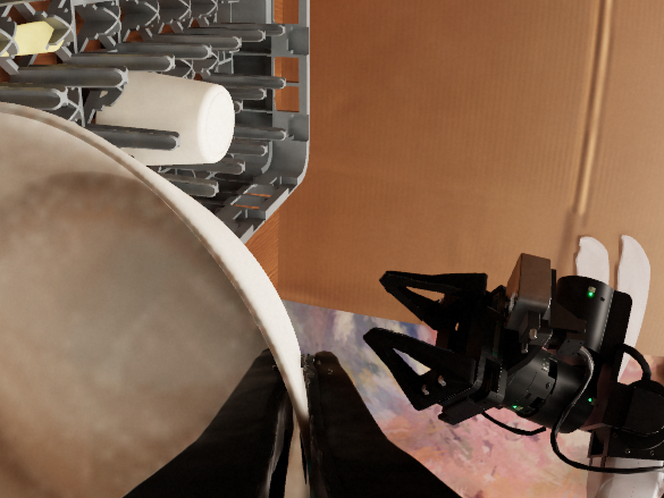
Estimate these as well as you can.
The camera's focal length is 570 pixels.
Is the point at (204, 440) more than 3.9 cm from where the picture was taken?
Yes
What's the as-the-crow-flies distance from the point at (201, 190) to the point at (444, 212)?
Roughly 47.2 cm
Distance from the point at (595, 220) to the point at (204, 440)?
Roughly 80.2 cm
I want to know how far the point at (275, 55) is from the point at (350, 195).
Roughly 30.8 cm
